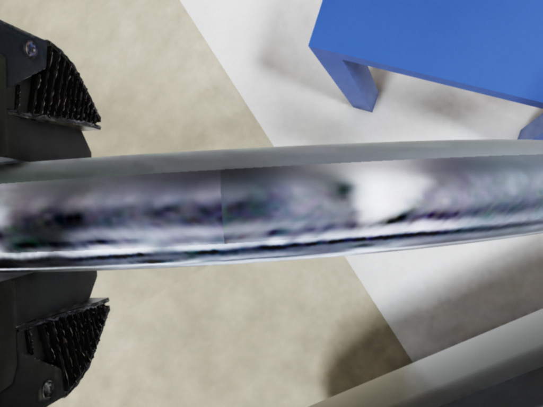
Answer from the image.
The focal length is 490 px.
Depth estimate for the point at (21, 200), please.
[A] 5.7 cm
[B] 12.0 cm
B
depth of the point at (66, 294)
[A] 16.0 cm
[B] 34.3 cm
A
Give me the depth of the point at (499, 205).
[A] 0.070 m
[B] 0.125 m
B
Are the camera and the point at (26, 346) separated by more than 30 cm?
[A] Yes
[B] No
B
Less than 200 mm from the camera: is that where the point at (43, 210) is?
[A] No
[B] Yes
B
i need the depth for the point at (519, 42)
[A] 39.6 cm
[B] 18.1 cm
A
